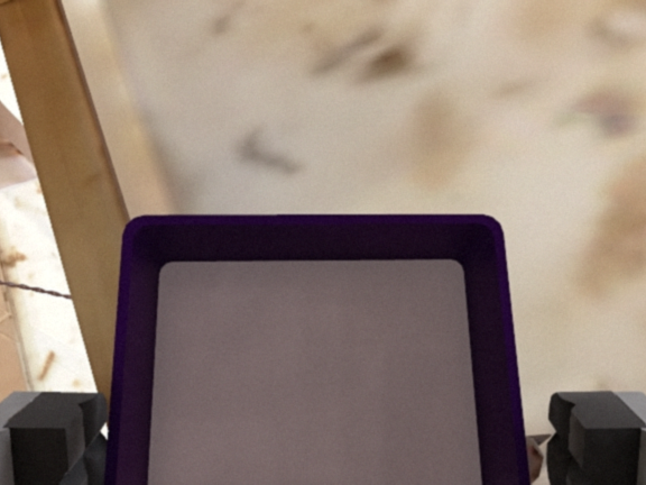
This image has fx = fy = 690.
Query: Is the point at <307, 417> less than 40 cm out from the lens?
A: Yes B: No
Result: A
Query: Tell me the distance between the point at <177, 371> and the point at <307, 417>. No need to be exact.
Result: 3 cm.
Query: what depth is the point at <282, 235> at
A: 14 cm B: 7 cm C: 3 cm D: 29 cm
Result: A
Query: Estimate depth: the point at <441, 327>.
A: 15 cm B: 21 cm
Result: A
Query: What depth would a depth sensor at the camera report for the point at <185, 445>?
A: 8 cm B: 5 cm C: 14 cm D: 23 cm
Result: C
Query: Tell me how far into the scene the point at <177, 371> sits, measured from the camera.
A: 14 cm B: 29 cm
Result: A
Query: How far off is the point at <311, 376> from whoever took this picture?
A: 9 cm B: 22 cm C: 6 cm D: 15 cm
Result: D
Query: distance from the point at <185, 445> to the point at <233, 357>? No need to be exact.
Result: 2 cm.
